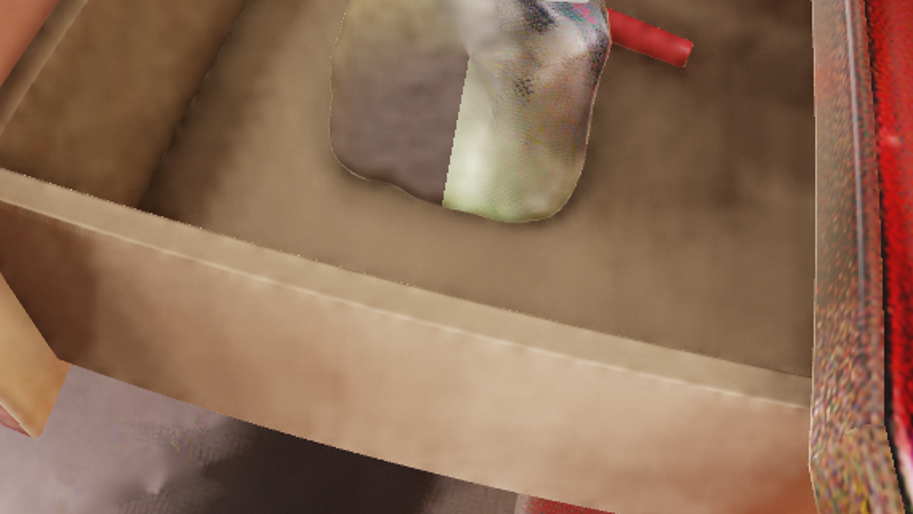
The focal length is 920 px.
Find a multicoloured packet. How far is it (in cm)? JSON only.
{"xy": [414, 112], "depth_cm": 32.2}
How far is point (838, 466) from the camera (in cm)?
14.3
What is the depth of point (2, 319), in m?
0.233
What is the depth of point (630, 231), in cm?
33.3
